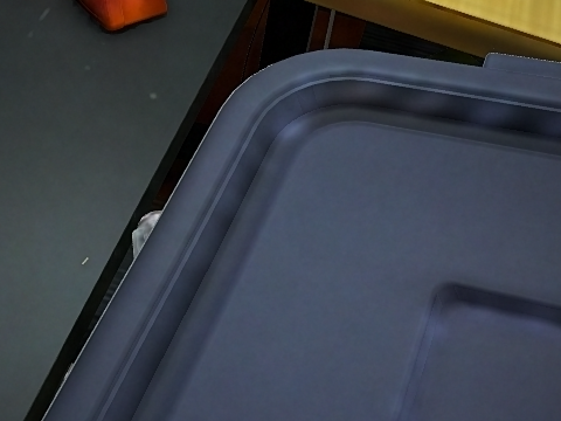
- distance from camera to the point at (340, 220): 28 centimeters
- depth order the point at (16, 213) vs the point at (236, 371) - farther: the point at (16, 213)
- 3D distance between the point at (101, 391) and the point at (74, 152): 26 centimeters
- nearest to cam (the point at (101, 391)|the point at (376, 88)): the point at (101, 391)
- viewer distance to the point at (74, 152): 48 centimeters
- the point at (213, 335) distance to camera: 26 centimeters
